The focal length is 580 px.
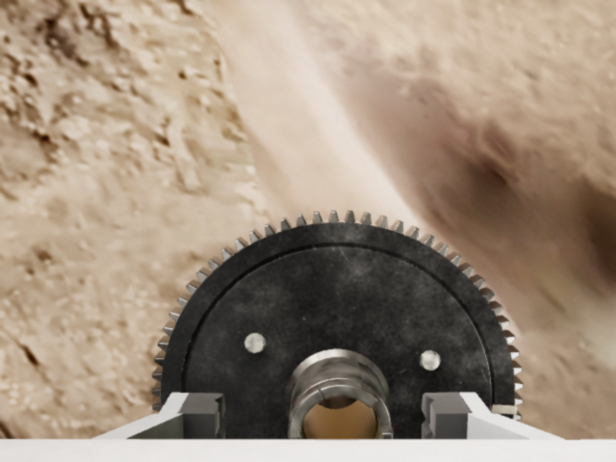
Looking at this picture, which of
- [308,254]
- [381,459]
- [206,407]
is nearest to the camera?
[381,459]

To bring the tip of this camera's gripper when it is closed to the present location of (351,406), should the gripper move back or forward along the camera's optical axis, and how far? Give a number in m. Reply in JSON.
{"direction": "forward", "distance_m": 0.028}

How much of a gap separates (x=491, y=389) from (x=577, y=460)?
2.93 inches

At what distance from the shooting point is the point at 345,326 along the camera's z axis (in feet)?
0.580

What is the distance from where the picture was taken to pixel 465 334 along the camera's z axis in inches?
6.96

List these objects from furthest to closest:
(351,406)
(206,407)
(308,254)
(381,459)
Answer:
(351,406) > (308,254) > (206,407) > (381,459)

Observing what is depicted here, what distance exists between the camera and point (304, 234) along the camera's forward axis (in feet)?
0.576

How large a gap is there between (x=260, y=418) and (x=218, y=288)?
0.043 meters

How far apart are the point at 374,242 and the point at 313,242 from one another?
19mm

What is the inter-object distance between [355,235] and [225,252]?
1.58 inches

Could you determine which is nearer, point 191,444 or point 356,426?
point 191,444

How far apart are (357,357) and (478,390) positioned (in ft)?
0.128

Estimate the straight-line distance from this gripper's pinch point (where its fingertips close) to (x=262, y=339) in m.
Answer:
0.029

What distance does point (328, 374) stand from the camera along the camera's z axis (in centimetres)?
16.2

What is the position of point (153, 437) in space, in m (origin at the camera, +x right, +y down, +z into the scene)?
(-0.037, 0.050, 0.139)

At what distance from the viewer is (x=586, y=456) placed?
0.106m

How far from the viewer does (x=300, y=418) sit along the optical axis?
155mm

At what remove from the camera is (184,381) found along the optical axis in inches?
7.07

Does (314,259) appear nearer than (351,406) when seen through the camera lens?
Yes

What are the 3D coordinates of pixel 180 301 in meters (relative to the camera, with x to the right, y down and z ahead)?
(-0.039, 0.022, 0.179)

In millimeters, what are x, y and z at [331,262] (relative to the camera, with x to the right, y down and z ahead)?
(7, 9, 175)

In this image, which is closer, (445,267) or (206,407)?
(206,407)

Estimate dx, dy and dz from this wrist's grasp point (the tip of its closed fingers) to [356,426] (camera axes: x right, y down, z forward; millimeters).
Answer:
(11, 7, 12)

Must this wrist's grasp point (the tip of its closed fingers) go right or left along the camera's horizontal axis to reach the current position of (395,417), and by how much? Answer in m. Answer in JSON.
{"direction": "right", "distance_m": 0.023}

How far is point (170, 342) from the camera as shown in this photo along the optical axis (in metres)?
0.180

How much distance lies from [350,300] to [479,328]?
0.134 ft

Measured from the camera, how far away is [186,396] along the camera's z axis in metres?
0.159
